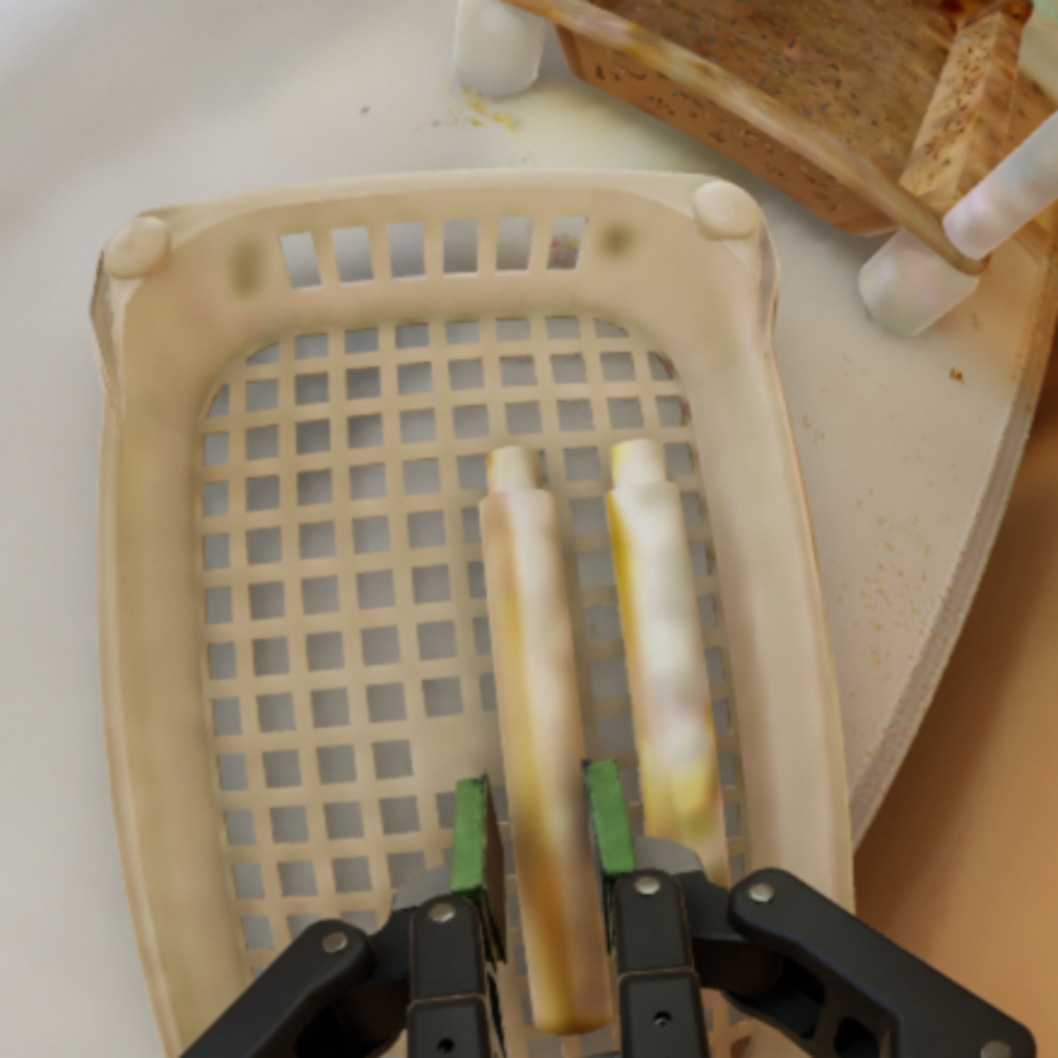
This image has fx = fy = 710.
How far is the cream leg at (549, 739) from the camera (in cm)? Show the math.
Physical size ≈ 1.9 cm
Opposite edges: (501, 745), (583, 736)
Size in the image = √((583 - 501)² + (745 - 736)²) = 82 px
Distance = focal length · physical size / size in the image = 710 · 1.9 / 82 = 16.5 cm
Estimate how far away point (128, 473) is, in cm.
15.2
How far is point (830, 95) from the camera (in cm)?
22.8
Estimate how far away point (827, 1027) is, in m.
0.093
